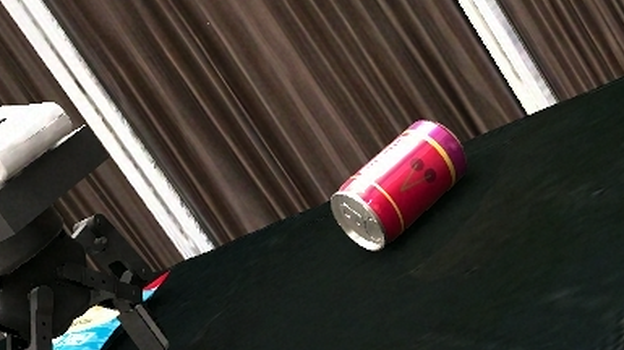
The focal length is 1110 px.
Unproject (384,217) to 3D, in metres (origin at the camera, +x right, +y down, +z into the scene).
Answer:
(0.048, 0.028, 0.733)

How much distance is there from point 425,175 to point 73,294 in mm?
245

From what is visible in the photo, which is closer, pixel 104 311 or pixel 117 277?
pixel 117 277

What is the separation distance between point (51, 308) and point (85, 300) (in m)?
0.034

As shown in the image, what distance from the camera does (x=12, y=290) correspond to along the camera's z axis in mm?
693

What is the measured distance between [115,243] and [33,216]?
12.5 centimetres

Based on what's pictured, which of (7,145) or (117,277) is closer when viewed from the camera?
(7,145)

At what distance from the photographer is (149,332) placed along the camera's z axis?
2.500 feet

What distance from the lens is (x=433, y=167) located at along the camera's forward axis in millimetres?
754

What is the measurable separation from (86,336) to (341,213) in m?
0.291

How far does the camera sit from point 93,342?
36.58 inches

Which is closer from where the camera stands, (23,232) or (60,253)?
(23,232)

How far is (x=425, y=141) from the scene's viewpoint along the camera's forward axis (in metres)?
0.760

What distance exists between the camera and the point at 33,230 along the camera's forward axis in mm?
687

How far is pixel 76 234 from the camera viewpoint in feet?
2.468

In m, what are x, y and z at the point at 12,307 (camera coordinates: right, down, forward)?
(-0.185, 0.082, 0.690)

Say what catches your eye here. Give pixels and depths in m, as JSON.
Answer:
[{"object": "red drink can", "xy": [427, 175], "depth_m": 0.750}]

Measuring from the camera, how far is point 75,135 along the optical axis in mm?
681
